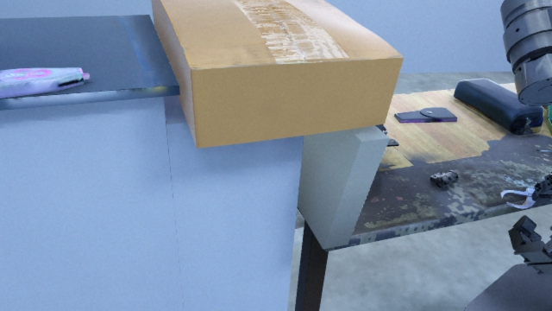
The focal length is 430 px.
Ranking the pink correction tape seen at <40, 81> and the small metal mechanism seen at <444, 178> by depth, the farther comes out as the small metal mechanism.
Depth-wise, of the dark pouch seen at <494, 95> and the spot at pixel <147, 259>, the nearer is the spot at pixel <147, 259>.
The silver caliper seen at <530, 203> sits 729 mm from the camera.
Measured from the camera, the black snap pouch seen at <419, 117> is 987 mm away.
